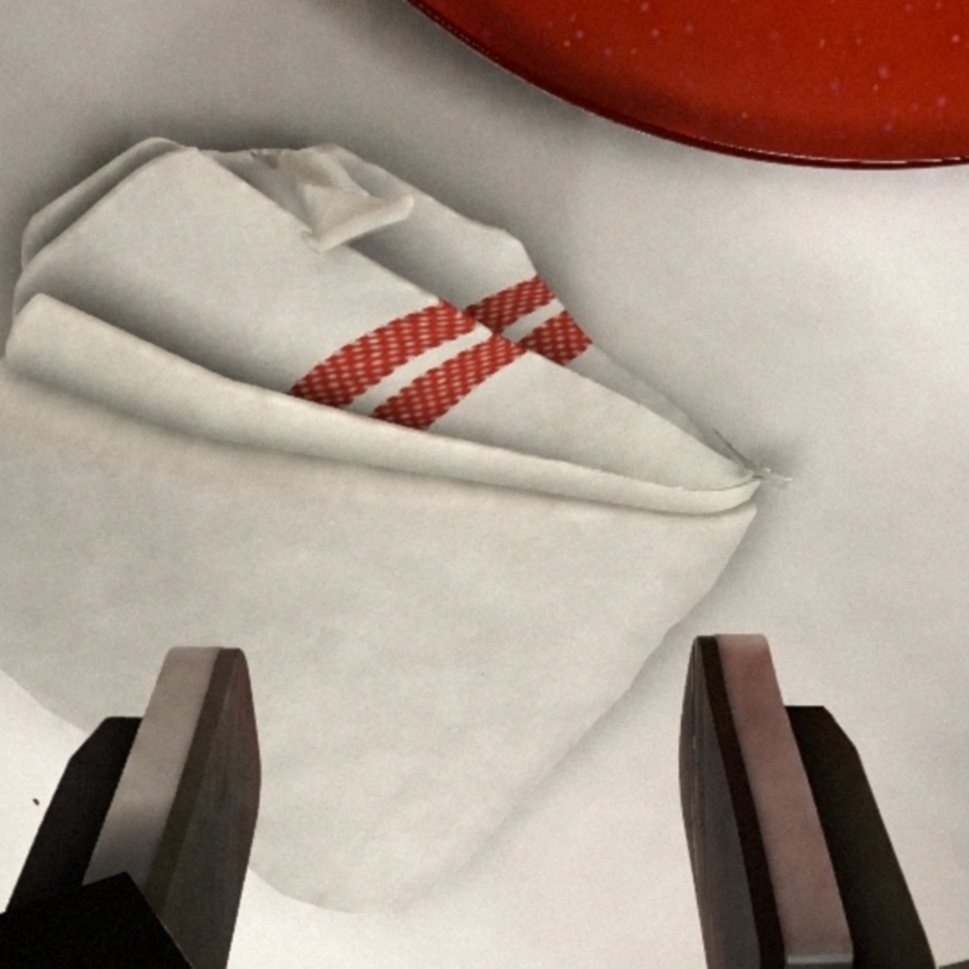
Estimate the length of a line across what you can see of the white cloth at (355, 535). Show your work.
Physical size ≈ 16.4 cm
Endpoints: (21, 261), (589, 727)
Size in pixels = √((589 - 21)² + (727 - 261)²) = 735 px
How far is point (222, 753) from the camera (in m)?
0.106
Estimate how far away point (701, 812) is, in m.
0.108
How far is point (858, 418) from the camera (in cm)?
27.3
